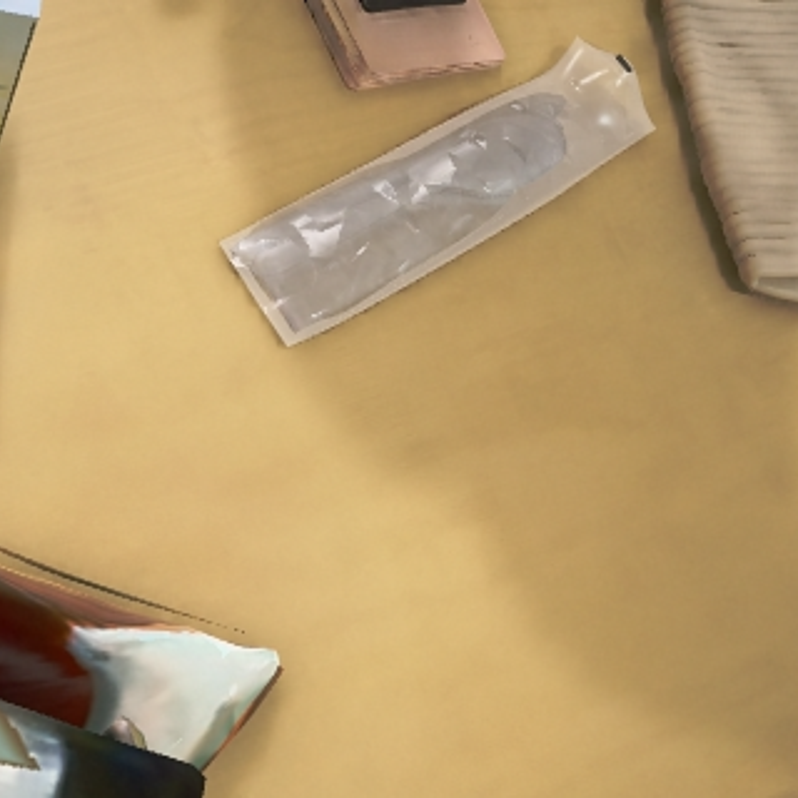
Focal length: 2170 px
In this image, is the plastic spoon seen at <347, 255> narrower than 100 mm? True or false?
True
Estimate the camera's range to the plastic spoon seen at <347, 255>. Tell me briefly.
Maybe 834 mm.
